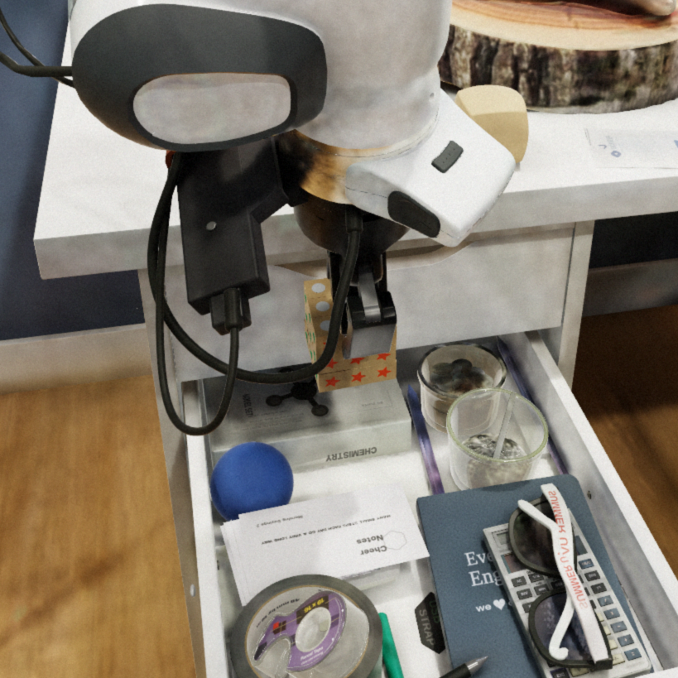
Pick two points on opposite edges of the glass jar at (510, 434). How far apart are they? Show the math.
Real size ~ 8.0 cm
Opposite edges: (448, 441), (547, 431)
Size in pixels = sqrt((547 - 448)**2 + (441 - 431)**2) = 100 px
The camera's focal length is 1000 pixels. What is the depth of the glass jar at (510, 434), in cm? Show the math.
Depth = focal length * real size / size in pixels = 1000 * 8.0 / 100 = 80.0 cm
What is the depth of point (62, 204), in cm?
72.0
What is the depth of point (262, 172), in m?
0.544
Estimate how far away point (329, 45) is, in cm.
44.7
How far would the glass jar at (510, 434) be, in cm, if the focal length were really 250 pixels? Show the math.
Depth = focal length * real size / size in pixels = 250 * 8.0 / 100 = 20.0 cm
